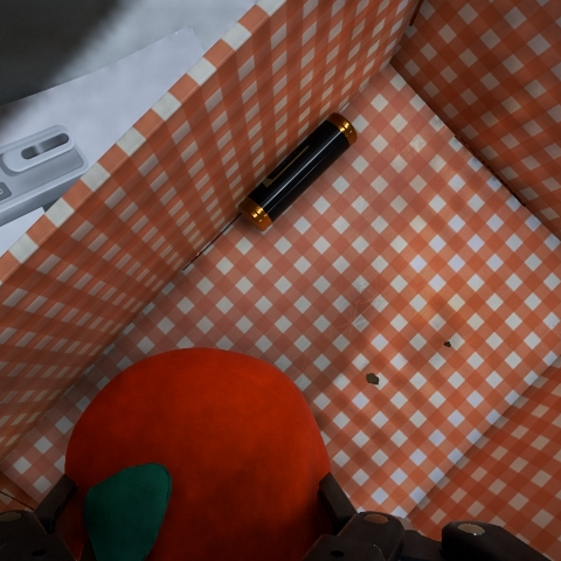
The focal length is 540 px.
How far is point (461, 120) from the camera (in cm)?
19.8
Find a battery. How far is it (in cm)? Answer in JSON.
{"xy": [303, 167], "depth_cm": 19.4}
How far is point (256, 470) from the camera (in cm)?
12.8
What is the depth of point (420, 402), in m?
0.209
